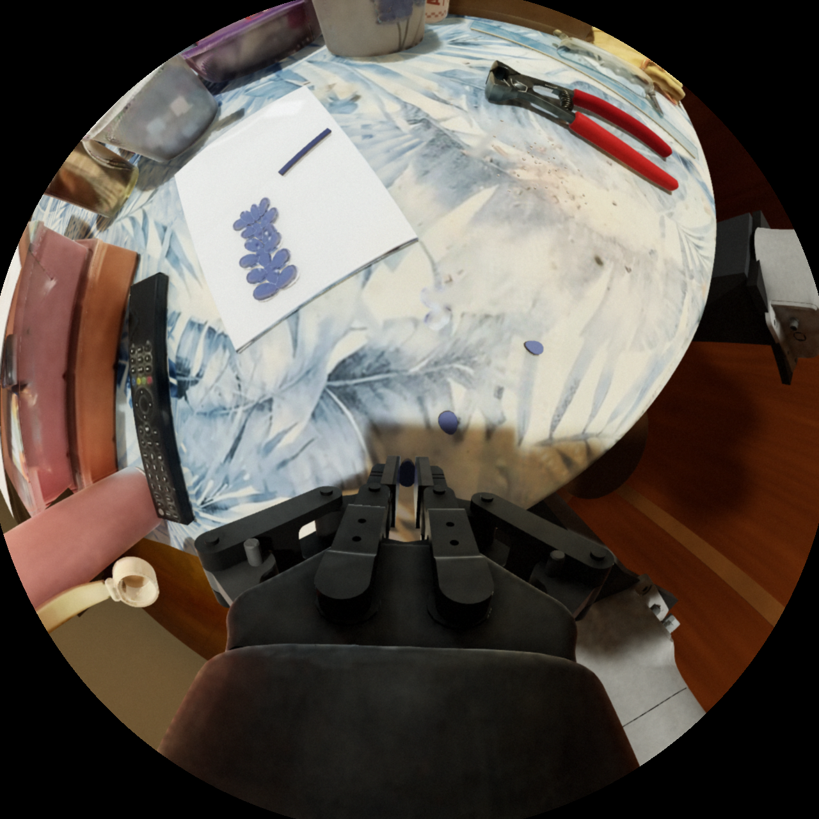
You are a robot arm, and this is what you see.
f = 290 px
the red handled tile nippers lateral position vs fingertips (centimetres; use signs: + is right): 7
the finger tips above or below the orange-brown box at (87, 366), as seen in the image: below
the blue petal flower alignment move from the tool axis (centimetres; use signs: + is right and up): -9, 15
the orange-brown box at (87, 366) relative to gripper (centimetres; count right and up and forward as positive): -28, 7, 1
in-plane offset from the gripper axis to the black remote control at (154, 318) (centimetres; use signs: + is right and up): -20, 10
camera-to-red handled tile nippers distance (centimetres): 13
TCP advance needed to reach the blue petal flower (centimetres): 4
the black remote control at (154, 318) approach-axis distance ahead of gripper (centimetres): 3
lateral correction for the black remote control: left
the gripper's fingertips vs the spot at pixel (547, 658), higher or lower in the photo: higher
